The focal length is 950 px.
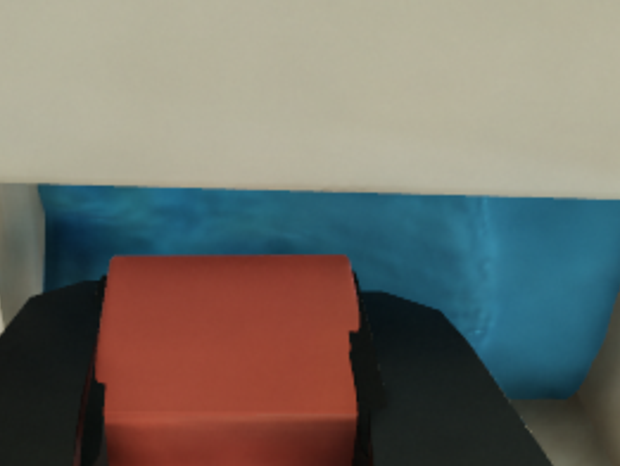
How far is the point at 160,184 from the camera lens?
0.313 feet

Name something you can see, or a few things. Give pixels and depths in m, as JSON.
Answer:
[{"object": "red arch block", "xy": [186, 417], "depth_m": 0.091}]

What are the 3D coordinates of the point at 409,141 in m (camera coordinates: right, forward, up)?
(0.010, 0.096, 0.009)

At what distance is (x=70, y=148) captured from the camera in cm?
9.1

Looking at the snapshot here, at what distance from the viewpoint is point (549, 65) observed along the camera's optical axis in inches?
3.67

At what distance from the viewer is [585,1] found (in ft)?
0.294

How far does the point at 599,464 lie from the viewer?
0.175 meters

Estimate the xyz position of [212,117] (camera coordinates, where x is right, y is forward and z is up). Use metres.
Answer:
(-0.010, 0.091, 0.011)

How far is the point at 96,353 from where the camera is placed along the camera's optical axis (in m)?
0.098

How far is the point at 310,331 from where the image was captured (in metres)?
0.102

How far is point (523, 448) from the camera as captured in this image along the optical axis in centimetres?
8.8

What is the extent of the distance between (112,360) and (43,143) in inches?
0.92
